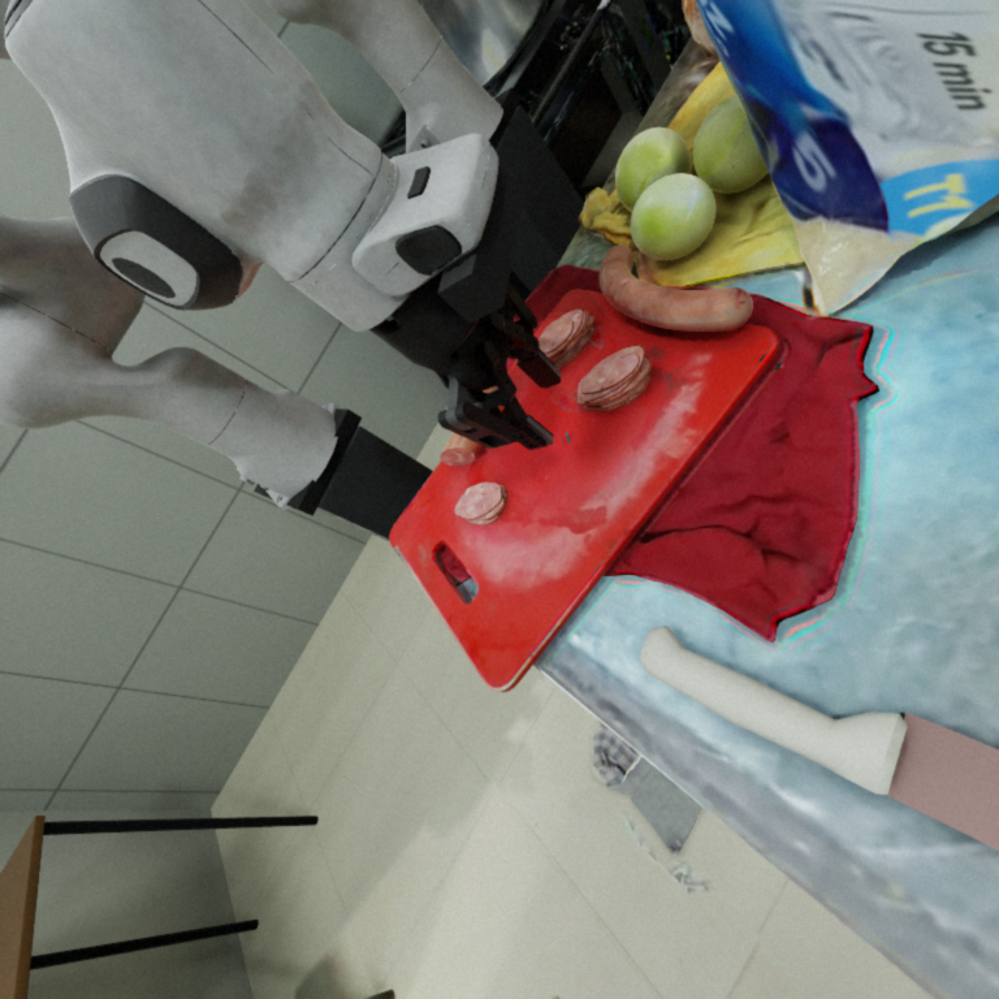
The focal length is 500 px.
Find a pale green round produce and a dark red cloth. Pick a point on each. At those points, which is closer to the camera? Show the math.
Pale green round produce: at (661, 230), depth ≈ 43.7 cm
Dark red cloth: at (744, 532), depth ≈ 32.9 cm
Comparison: 32.9 < 43.7
Answer: dark red cloth
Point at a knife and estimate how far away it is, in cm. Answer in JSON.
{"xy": [908, 762], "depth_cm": 23.4}
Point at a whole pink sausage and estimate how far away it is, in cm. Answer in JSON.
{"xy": [632, 298], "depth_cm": 43.2}
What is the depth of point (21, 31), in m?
0.186
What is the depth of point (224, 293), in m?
0.299
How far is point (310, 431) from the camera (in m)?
0.740
